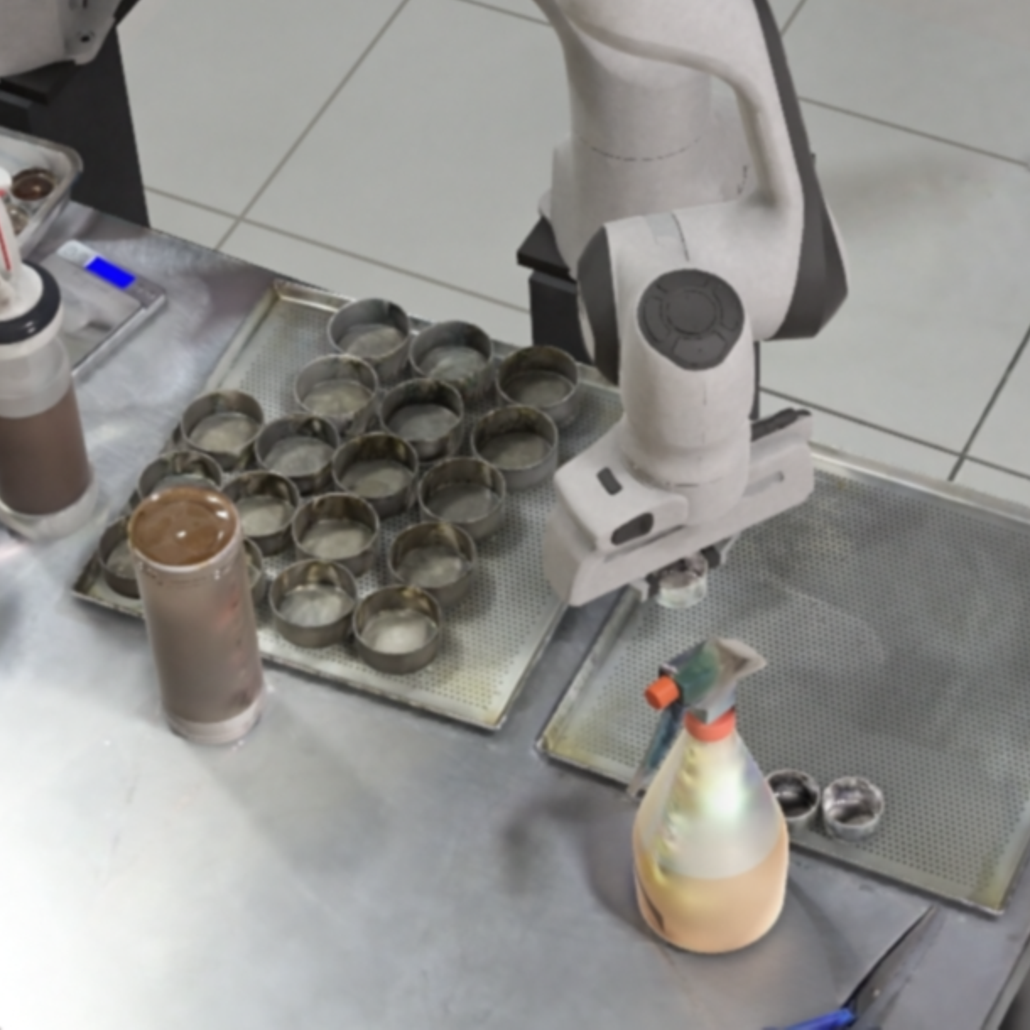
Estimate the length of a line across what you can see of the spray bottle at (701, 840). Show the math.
True size ≈ 10.4 cm
Endpoints: (631, 840), (788, 840)
Apparent size = 788 - 631 = 157 px
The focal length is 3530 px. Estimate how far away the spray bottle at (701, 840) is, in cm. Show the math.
Distance = focal length · true size / apparent size = 3530 · 10.4 / 157 = 233.8 cm
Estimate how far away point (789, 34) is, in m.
4.36
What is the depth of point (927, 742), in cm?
248.9
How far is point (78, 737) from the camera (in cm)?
254.1
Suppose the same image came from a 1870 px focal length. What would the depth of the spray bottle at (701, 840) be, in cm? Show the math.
Distance = focal length · true size / apparent size = 1870 · 10.4 / 157 = 123.9 cm
